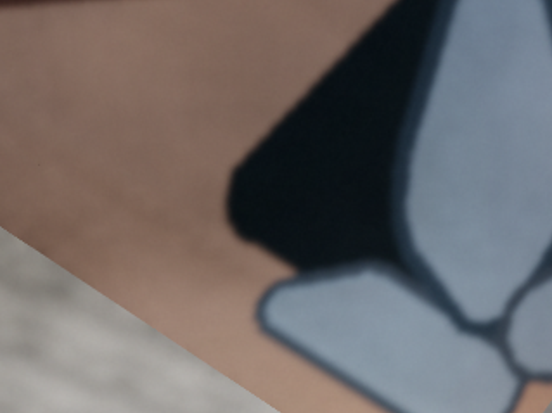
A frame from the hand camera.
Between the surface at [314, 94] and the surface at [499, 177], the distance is 2.2 centimeters.
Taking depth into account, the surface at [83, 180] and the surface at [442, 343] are 4.3 centimeters apart.
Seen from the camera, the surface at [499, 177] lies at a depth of 14.5 centimeters.
